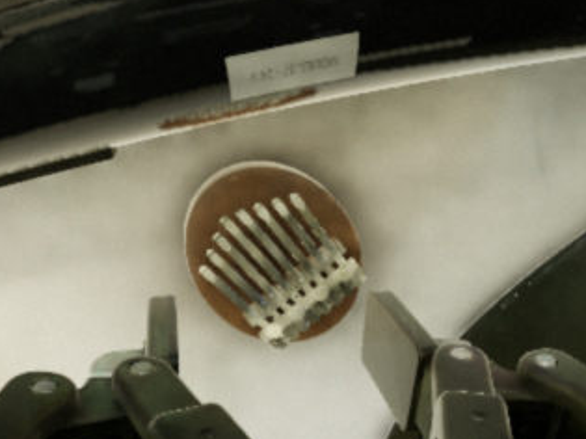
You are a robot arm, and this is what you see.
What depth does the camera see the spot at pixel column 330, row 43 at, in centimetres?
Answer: Estimated at 13.2 centimetres.
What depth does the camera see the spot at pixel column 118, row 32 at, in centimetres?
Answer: Estimated at 11.8 centimetres.
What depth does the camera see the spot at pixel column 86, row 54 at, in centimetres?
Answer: Estimated at 11.9 centimetres.
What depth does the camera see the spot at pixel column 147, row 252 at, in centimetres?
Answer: Estimated at 21.6 centimetres.
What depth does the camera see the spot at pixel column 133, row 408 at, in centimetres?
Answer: Estimated at 10.3 centimetres.
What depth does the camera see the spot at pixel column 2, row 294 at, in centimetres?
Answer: Estimated at 21.0 centimetres.
